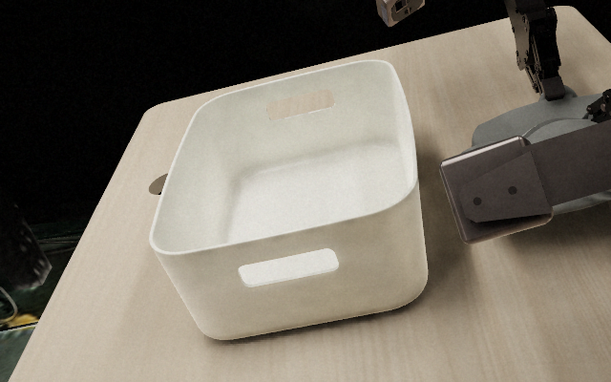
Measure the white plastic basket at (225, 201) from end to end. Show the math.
Real span ≈ 22.5 cm
Opposite edges: (150, 227), (417, 177)
Span in the image = √((417 − 150)² + (227 − 177)²) = 272 px
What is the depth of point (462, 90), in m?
0.797
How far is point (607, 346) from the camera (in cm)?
44.1
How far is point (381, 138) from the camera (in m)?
0.727
